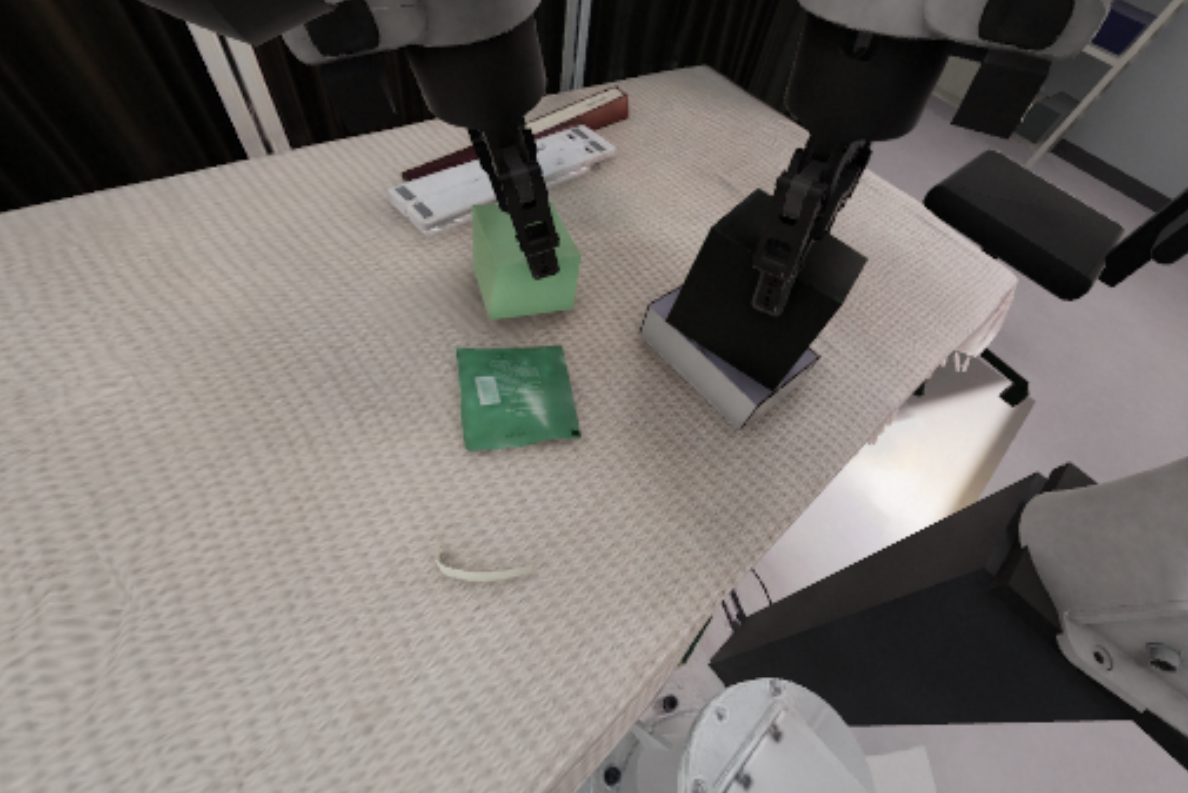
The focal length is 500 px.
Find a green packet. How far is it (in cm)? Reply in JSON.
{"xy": [528, 380], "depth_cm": 40.2}
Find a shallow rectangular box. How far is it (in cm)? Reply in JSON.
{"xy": [742, 394], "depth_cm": 39.9}
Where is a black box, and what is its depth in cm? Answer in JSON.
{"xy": [758, 351], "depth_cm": 38.3}
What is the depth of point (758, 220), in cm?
35.8
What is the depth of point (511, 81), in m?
0.276
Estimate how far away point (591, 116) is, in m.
0.632
